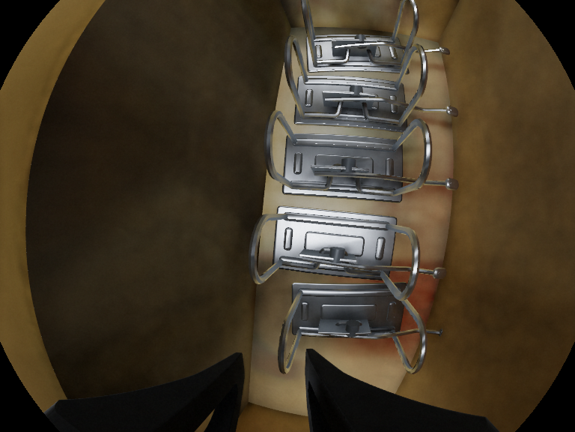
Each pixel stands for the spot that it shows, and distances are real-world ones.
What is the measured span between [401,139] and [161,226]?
126mm

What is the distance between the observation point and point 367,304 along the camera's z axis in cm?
13.3

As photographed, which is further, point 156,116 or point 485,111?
point 485,111

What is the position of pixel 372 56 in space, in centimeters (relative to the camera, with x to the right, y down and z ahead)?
(6.4, -11.9, 12.2)

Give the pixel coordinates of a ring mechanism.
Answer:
[308,302]

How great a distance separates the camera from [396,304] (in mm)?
129

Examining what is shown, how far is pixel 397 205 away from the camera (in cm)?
13.0

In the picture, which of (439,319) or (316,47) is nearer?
(439,319)

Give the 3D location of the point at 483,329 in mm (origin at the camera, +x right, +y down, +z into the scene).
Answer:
(96, 56, 64)

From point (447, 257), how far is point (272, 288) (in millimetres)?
127

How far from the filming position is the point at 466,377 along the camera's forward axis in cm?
6.1

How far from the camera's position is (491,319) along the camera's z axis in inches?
2.41

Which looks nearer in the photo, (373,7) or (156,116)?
(156,116)

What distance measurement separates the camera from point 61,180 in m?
0.029

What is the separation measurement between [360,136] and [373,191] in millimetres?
39

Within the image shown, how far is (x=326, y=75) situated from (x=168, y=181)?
0.454ft

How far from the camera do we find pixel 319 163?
13.9 centimetres

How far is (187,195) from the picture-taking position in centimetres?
7.7
